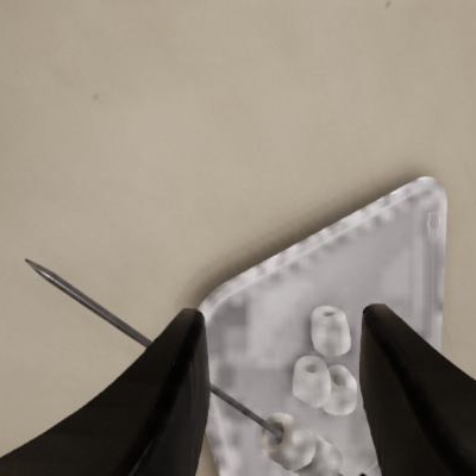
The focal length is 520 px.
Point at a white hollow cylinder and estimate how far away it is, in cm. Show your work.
Pixel: (295, 439)
Edges: (274, 461), (300, 423)
Apparent size = √((300 - 274)² + (461 - 423)²) = 46 px
Physical size ≈ 1.9 cm
Depth = focal length × physical size / apparent size = 520 × 1.9 / 46 = 21.5 cm
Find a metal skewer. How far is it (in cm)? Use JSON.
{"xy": [66, 289], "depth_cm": 13.0}
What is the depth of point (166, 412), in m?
0.08
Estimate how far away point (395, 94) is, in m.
0.29
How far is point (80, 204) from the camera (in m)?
0.20
